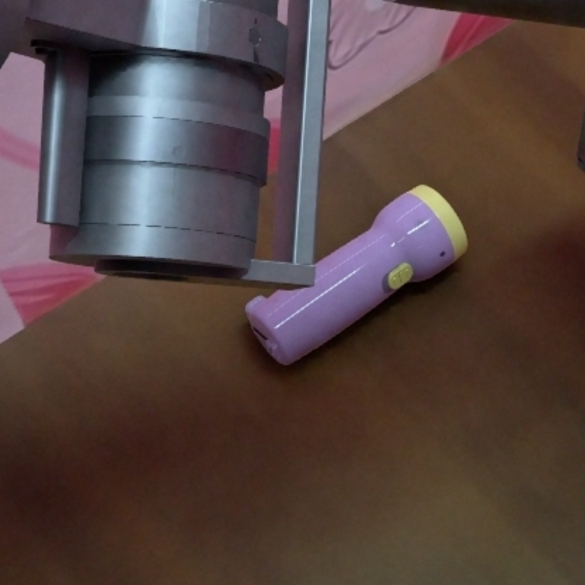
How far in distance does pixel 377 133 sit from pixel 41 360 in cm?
23.5

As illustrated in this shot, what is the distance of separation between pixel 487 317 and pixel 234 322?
5.29 inches

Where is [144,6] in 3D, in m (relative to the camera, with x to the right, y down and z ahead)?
(-0.044, -0.085, 0.514)

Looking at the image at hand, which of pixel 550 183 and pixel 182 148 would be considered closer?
pixel 182 148

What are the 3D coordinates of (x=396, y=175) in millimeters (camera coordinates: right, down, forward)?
(59, -66, 973)

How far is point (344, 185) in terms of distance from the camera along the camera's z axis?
97.0 centimetres

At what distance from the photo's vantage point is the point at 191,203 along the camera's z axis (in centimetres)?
52.0

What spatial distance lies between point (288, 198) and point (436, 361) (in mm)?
361

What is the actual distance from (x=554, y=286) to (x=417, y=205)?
0.295 feet

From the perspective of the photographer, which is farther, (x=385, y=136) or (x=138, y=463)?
(x=385, y=136)

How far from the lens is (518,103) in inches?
39.35

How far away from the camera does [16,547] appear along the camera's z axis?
2.791ft

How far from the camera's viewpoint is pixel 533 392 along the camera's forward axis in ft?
2.925

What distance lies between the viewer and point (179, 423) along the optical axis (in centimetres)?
88.7

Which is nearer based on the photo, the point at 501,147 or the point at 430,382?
the point at 430,382

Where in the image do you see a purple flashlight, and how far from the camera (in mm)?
[288,326], 879 mm

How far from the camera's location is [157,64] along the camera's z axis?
0.520m

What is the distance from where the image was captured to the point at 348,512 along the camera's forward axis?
85.6cm
